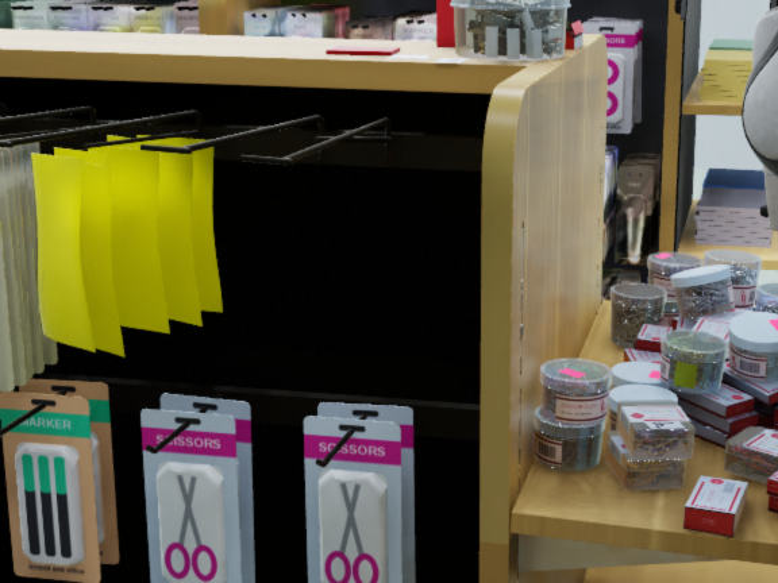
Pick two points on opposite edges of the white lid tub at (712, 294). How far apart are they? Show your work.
Real size ≈ 5.7 cm
Edge pixels: (676, 304), (733, 294)
Apparent size = √((733 − 676)² + (304 − 294)²) = 58 px
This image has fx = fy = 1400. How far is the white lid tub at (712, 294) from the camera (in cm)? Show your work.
Depth = focal length × real size / apparent size = 1400 × 5.7 / 58 = 137.6 cm
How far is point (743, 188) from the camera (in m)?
3.054
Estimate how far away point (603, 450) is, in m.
1.219
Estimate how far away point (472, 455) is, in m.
1.399
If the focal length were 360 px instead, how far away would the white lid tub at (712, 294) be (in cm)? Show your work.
Depth = focal length × real size / apparent size = 360 × 5.7 / 58 = 35.4 cm
